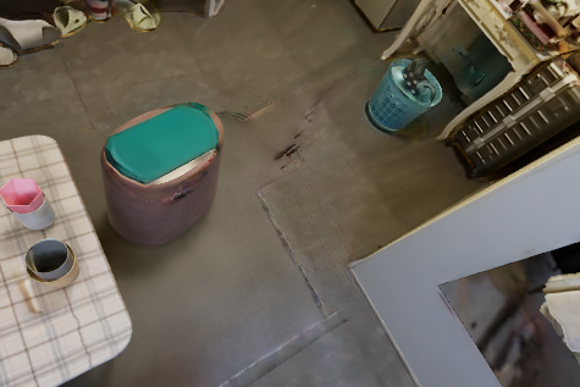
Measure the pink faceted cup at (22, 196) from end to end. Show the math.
Physical size ≈ 8.1 cm
Edge pixels: (11, 179), (32, 211)
Apparent size = √((32 − 11)² + (211 − 179)²) = 38 px
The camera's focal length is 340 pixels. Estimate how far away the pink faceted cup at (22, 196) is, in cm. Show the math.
Distance from the camera = focal length × physical size / apparent size = 340 × 8.1 / 38 = 72.5 cm
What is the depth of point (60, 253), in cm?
76.1
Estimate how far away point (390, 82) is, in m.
1.878
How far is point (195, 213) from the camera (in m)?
1.343
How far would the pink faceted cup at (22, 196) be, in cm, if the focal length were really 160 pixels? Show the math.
Distance from the camera = focal length × physical size / apparent size = 160 × 8.1 / 38 = 34.1 cm
